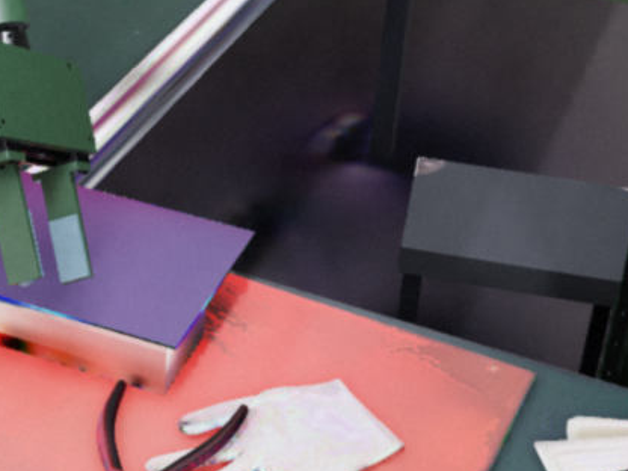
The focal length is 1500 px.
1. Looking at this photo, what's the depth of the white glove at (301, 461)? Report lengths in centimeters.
Maybe 107.0 centimeters.
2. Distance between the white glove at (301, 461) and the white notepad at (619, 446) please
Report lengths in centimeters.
That's roughly 23.8 centimeters.
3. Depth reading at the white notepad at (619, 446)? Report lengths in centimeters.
112.4 centimeters or so.
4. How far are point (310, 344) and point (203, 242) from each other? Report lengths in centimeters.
About 12.3 centimeters.
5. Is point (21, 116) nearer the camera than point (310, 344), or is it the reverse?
Should be point (21, 116).
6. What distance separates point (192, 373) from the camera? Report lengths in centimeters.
I'd say 115.6 centimeters.
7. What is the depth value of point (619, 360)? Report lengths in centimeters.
I'd estimate 163.7 centimeters.
